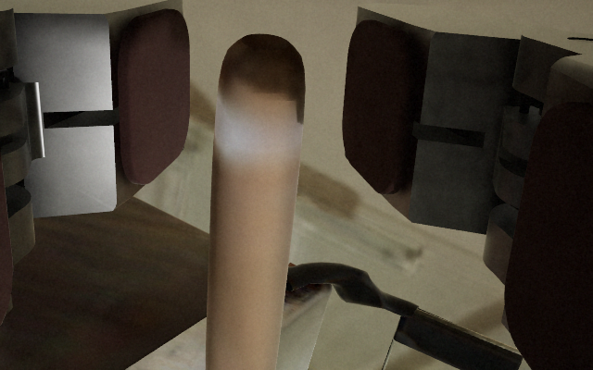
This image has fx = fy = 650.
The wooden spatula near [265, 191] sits 144 millimetres from the camera.
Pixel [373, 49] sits 121 millimetres from the camera.
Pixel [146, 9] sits 115 millimetres from the camera.
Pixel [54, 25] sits 98 millimetres from the camera.
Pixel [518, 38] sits 101 millimetres from the camera.
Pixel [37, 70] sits 100 millimetres from the camera.
